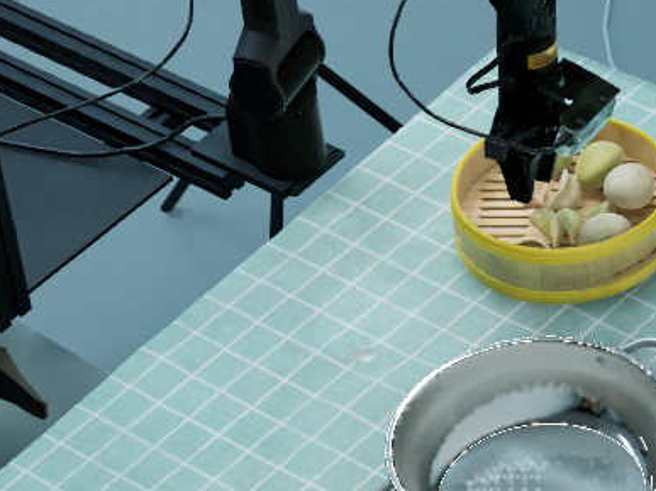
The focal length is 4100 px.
[request] What is the distance between the camera and point x=589, y=385? Use a full sentence.
[reply] From the viewpoint of this photo, point x=589, y=385 is 3.82 meters away.
[request] please estimate depth for the silver pot at x=594, y=446
Use a full sentence.
[reply] The z-distance from the camera to the silver pot at x=594, y=446 is 3.80 meters.
[request] Compute the depth of the green round bun at x=589, y=166 in camera coordinates. Use a full sentence.
[reply] From where the picture was taken, the green round bun at x=589, y=166 is about 4.02 meters away.
[request] How far is the white round bun at x=633, y=178 from the silver pot at x=594, y=446? Use a full sentence.
[reply] distance from the white round bun at x=633, y=178 to the silver pot at x=594, y=446 is roughly 0.32 meters
